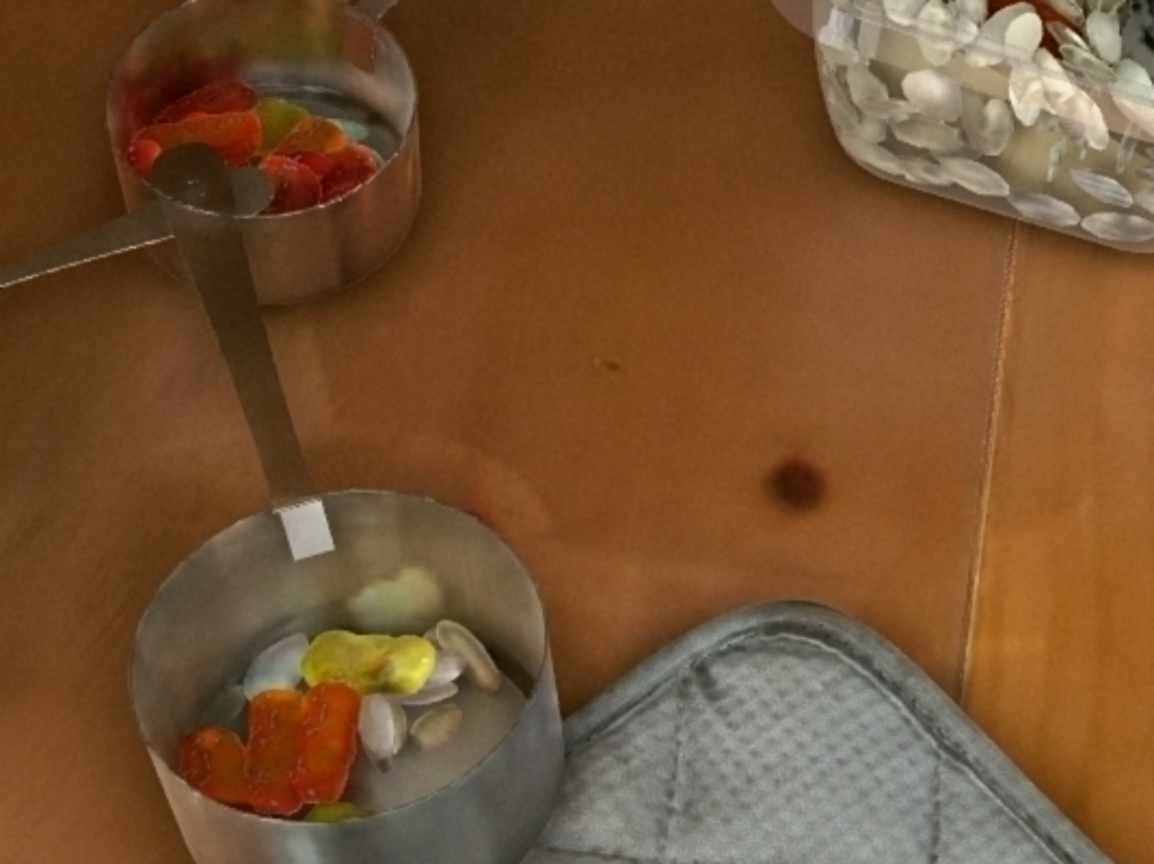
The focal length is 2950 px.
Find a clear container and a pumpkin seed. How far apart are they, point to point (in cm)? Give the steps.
Clear container: at (908, 119), depth: about 69.3 cm
Pumpkin seed: at (485, 672), depth: about 63.3 cm
Difference in the image plane: about 15.9 cm
Depth difference = 69.3 - 63.3 = 6.0 cm
Straight-line distance = sqrt(difference in the image plane^2 + depth difference^2) = sqrt(15.9^2 + 6.0^2) = 17.0 cm
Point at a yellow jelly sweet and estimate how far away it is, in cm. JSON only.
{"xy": [390, 655], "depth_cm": 62.5}
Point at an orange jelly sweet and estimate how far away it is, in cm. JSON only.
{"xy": [327, 705], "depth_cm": 62.3}
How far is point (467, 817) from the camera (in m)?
0.58
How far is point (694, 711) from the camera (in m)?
0.63
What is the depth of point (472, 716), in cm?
62.8
